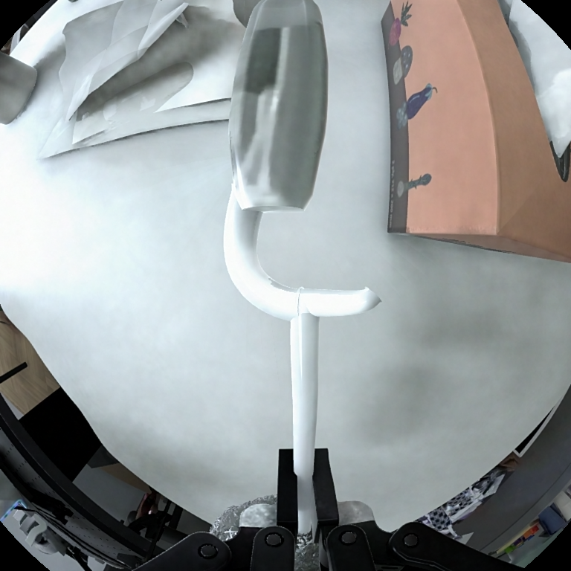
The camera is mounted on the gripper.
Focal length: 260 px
gripper pushed 1.5 inches where it points... still short of the tissue at (126,45)? Answer yes or no.
yes
If I wanted my jaws lined up with the tissue at (126,45), how far would I slide sideways? I need it in inches.
That's 5.3 inches left.
Gripper vs the tissue at (126,45) in the camera picture: move up or move down to point straight at it?
Up.
